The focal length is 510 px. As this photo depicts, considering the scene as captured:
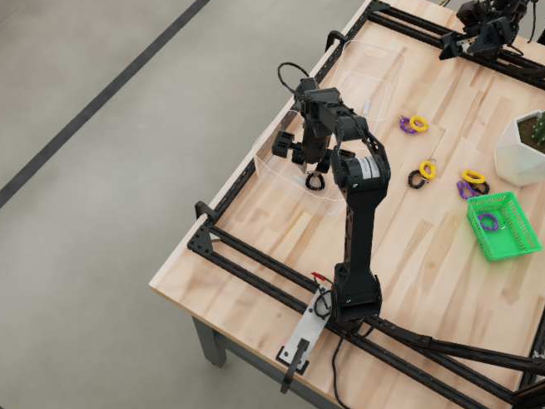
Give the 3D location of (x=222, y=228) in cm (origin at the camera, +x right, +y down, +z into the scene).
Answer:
(-11.9, 5.7, 119.4)

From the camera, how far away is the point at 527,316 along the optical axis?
1.116 metres

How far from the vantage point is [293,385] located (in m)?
1.441

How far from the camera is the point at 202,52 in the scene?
2670mm

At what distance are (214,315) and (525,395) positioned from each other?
62.1 cm

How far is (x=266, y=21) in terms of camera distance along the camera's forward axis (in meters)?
2.810

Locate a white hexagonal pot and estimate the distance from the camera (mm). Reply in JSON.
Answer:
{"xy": [529, 148], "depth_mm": 1163}

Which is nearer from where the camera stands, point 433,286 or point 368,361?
point 368,361

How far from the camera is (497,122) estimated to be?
1.389 metres

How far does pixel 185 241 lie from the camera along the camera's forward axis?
1.173 m

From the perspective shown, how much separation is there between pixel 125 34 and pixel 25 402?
6.177ft

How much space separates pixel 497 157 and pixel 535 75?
0.351 meters

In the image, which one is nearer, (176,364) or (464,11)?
(464,11)

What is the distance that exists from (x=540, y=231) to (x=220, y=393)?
3.906 ft

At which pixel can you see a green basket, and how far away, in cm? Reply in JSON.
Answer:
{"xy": [499, 242], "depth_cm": 120.1}

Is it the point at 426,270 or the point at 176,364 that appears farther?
the point at 176,364

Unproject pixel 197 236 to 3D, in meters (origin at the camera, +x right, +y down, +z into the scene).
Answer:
(-0.172, 0.073, 1.154)

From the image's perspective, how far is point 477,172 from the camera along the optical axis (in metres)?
1.288

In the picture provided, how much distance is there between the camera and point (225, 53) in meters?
2.673
